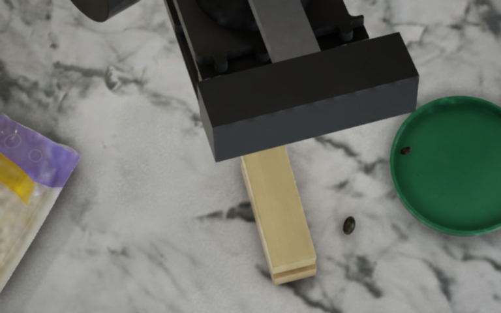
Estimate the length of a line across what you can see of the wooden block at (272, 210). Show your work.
Real span: about 2.6 cm
Opposite edges: (256, 215), (301, 203)
Apparent span = sqrt((301 - 256)^2 + (215 - 203)^2) = 47 px
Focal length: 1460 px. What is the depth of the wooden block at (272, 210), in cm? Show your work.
Distance from the camera = focal length * real span / apparent span = 1460 * 2.6 / 47 = 80.8 cm
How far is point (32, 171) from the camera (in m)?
0.83
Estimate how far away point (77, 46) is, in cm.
88.8
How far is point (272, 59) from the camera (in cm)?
62.6
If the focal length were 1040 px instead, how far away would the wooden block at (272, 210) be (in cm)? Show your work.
Distance from the camera = focal length * real span / apparent span = 1040 * 2.6 / 47 = 57.5 cm
